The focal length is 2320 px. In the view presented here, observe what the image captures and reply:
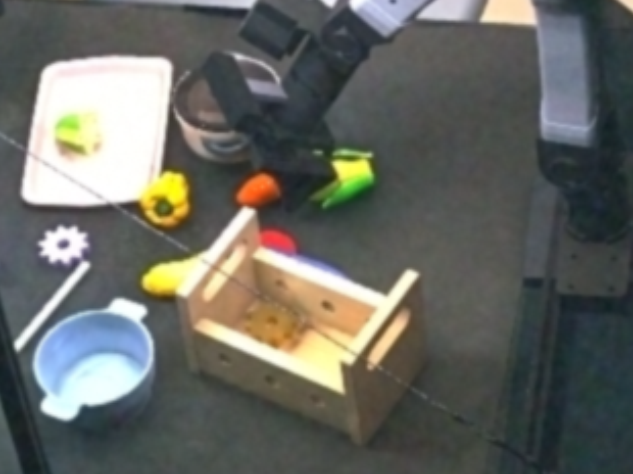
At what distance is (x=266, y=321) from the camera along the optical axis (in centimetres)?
232.9

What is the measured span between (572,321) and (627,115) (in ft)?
0.964

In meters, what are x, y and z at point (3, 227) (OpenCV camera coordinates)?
(-0.335, -0.010, 2.471)

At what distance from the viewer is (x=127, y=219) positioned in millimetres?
2463

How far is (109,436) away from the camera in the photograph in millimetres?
2270

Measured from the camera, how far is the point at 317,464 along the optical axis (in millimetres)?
2224

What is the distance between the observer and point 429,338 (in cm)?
231.7

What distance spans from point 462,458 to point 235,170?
46.0cm

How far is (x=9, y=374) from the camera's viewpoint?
6.539 ft

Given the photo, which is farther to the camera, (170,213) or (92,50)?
(92,50)

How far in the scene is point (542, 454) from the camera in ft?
7.251

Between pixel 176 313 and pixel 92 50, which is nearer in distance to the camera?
pixel 176 313

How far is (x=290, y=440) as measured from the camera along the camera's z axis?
2246 millimetres

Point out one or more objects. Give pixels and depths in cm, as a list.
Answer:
- blue gray bowl (88, 376): 231.9 cm
- starfruit (80, 135): 250.8 cm

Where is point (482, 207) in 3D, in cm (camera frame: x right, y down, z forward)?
(17.4, -3.1, 242.8)

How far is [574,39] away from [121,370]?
56.2cm

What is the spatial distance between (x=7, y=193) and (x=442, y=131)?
0.475m

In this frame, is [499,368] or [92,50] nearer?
[499,368]
